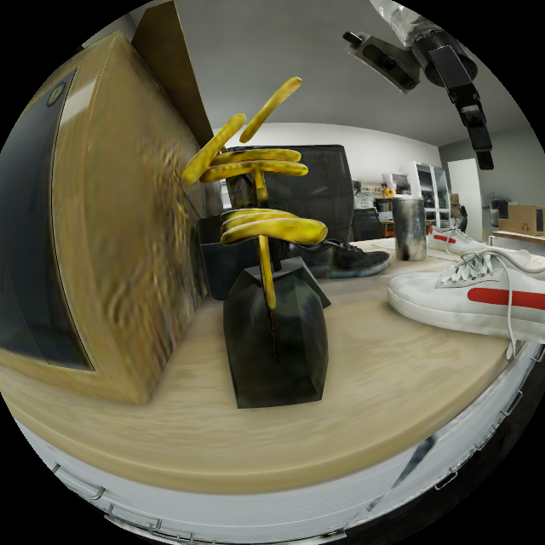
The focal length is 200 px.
dist pixel (243,236) to the cabinet drawer seen at (427,444)	8 inches.
dist pixel (295,182) to pixel (363,324)	14 inches.
dist the silver metal cylinder seen at (411,241) to the white red sneaker seen at (500,295)	14 inches.
dist pixel (320,438) to pixel (248,207)	17 inches.
dist pixel (76,342) to pixel (195,111)	14 inches.
the cabinet drawer seen at (427,444) vs the silver metal cylinder seen at (411,241) farther	The silver metal cylinder.
nearer to lens (the white red sneaker seen at (500,295) / pixel (248,207))	The white red sneaker seen at (500,295).
pixel (320,438) vs pixel (195,111) closest	Pixel (320,438).
